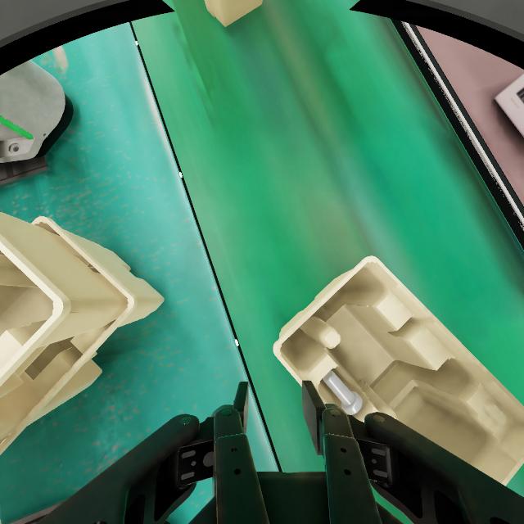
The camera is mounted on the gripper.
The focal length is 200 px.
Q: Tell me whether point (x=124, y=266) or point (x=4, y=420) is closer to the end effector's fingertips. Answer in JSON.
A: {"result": "point (x=4, y=420)"}
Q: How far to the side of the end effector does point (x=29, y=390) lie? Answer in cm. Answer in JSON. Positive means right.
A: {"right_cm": -23.8}
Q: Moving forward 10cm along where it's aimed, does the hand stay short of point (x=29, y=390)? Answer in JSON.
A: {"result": false}
